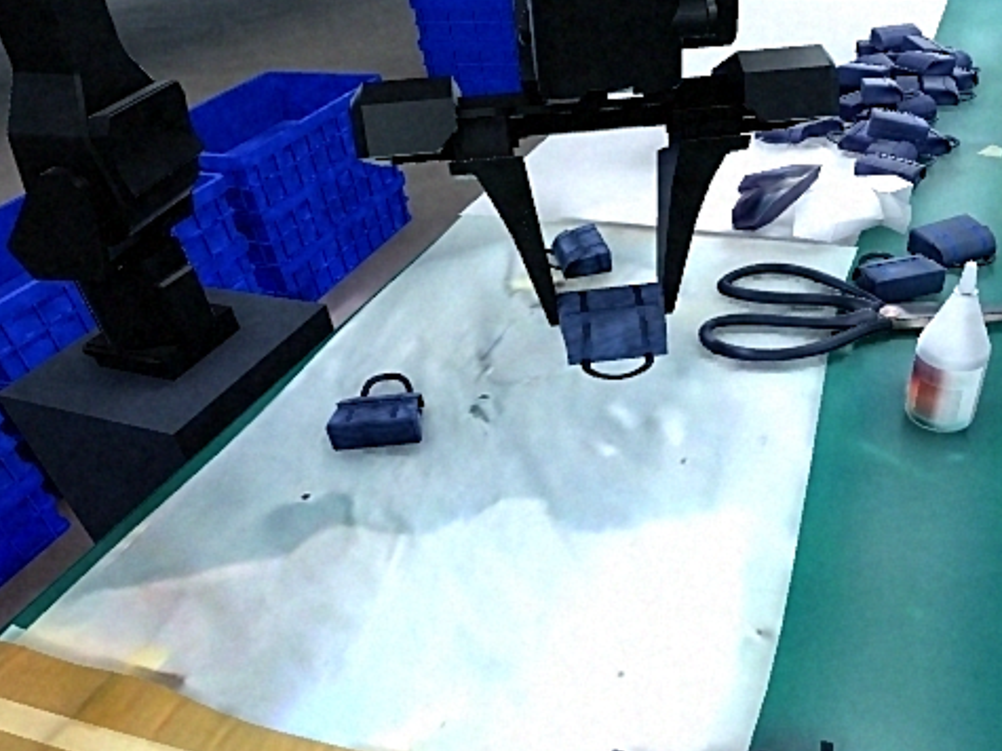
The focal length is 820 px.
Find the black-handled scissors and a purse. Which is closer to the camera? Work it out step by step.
Black-handled scissors: pixel (853, 323), depth: about 46.3 cm
Purse: pixel (640, 311), depth: about 33.6 cm
Comparison: 33.6 < 46.3
Closer to the camera: purse
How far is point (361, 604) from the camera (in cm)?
34.2
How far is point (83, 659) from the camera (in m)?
0.331
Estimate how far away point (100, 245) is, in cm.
42.7
